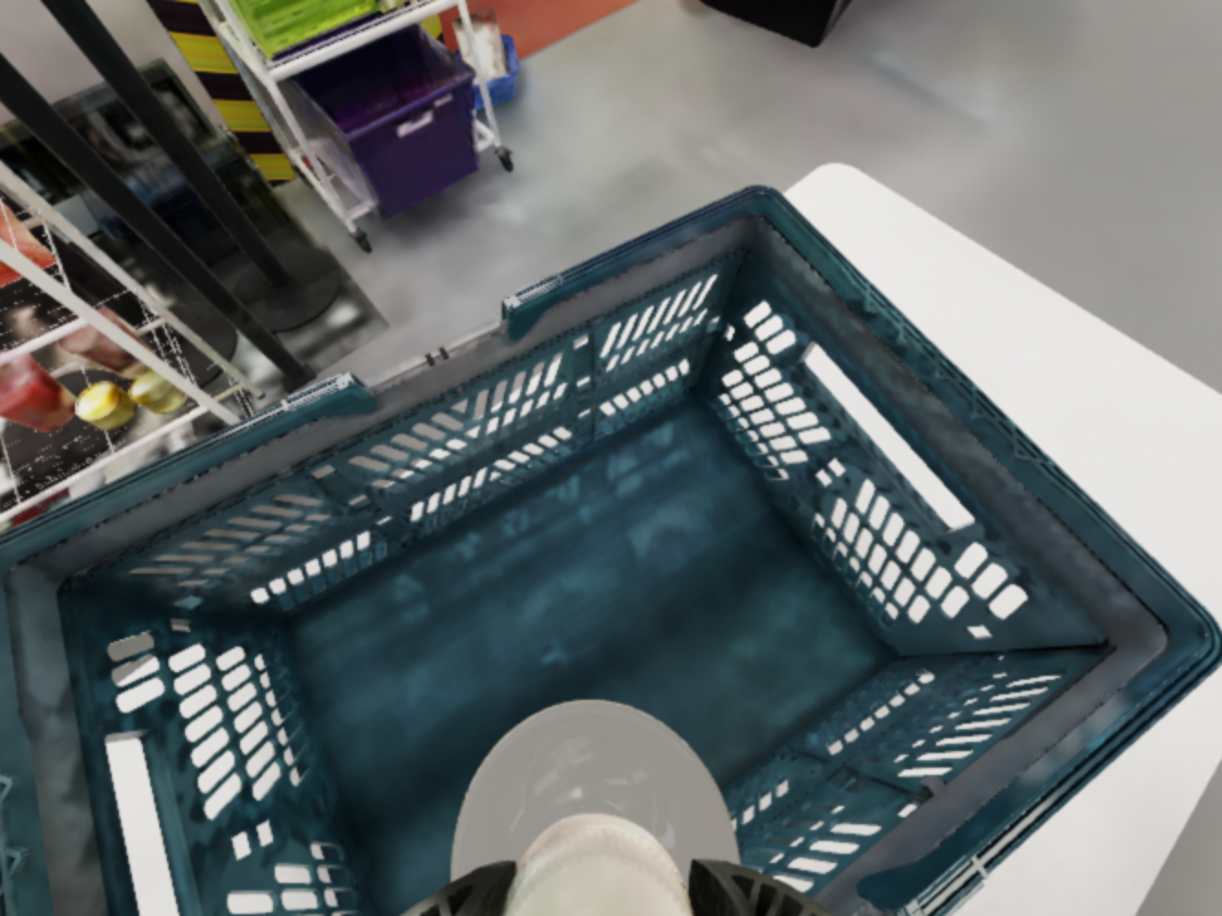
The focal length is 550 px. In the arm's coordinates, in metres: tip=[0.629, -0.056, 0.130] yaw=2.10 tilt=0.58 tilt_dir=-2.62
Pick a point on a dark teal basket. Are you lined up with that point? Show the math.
Dark teal basket: at (662, 579)
Spot straight below the gripper: (590, 773)
Gap right in the picture ~ 0.063 m
Gap up in the picture ~ 0.104 m
Picture right, in the arm's axes = (cos(yaw), sin(yaw)) = (cos(2.10), sin(2.10)) = (-0.505, 0.863)
Picture up, in the arm's axes = (-sin(yaw), cos(yaw)) = (-0.863, -0.505)
Move = gap right * picture right + gap up * picture up = 0.063 * (-0.505, 0.863) + 0.104 * (-0.863, -0.505) = (-0.122, 0.002) m
New position = tip + move = (0.629, -0.056) + (-0.122, 0.002) = (0.507, -0.054) m
Length of the move = sqrt((-0.122)**2 + 0.002**2) = 0.122 m
Lined up (within 0.02 m)? 0.122 >= 0.02, so no
